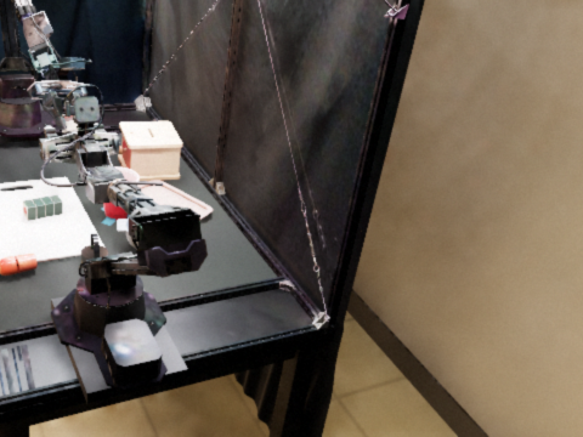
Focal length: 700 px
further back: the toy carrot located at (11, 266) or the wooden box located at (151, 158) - The wooden box
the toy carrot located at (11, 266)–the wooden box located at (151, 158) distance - 0.55 m
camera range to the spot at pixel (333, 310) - 1.45 m
